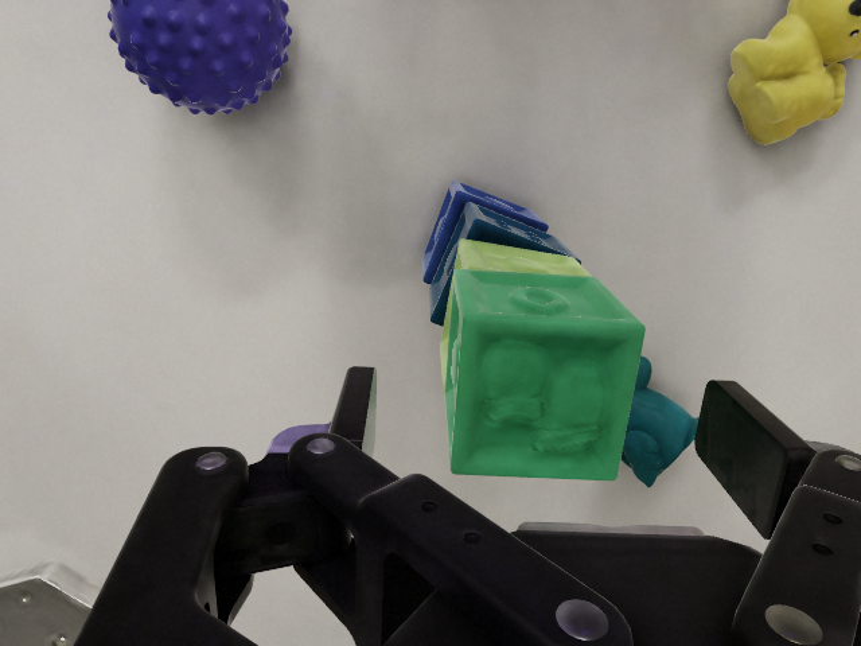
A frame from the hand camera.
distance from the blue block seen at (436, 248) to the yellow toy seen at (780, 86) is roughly 20.2 cm
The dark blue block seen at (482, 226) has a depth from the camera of 27.6 cm.
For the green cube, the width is 6.2 cm.
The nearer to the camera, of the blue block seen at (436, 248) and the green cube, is the green cube.
